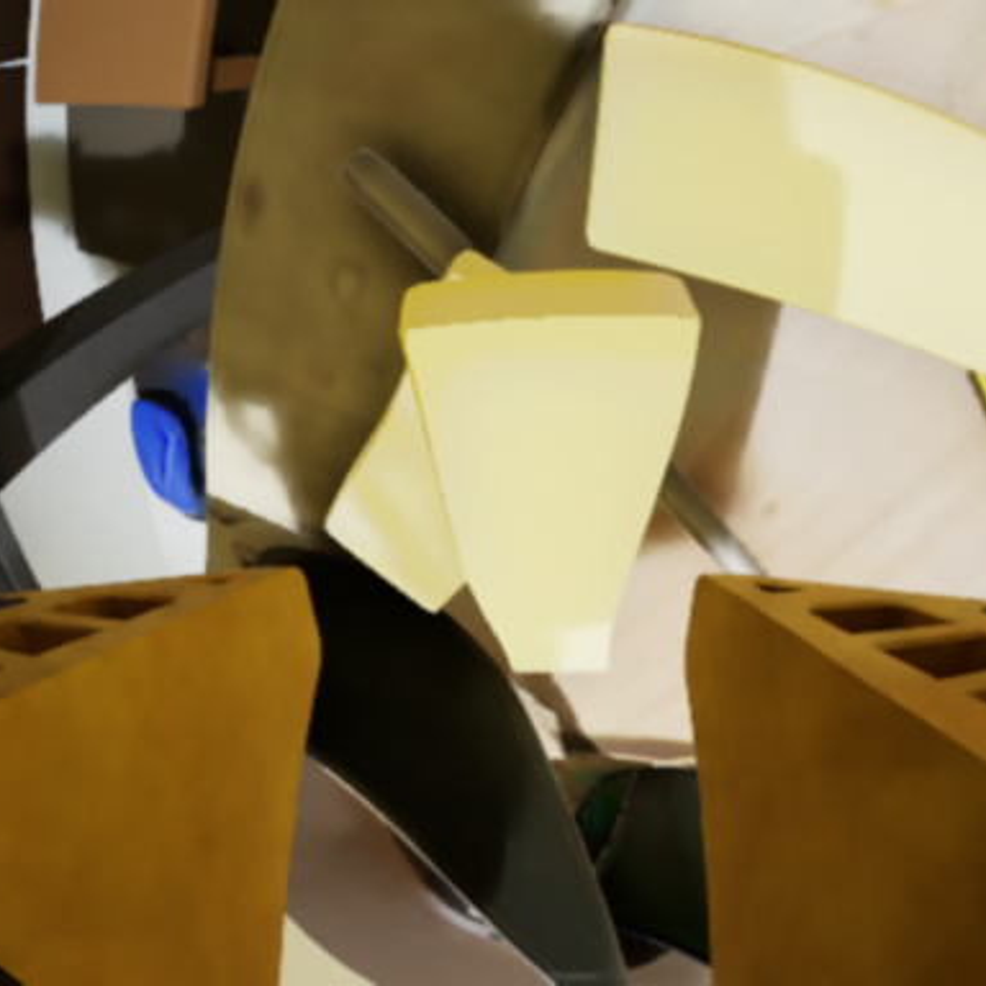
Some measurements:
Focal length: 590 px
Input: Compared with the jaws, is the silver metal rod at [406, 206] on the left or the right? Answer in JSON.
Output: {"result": "left"}
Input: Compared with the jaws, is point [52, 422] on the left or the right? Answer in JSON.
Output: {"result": "left"}
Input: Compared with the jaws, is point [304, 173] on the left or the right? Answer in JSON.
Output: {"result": "left"}
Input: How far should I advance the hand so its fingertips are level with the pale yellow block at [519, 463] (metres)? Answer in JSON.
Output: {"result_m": 0.013}
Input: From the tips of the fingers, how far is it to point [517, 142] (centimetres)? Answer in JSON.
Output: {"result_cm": 7.0}
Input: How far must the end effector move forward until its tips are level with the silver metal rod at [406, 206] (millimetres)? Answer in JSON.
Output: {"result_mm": 28}
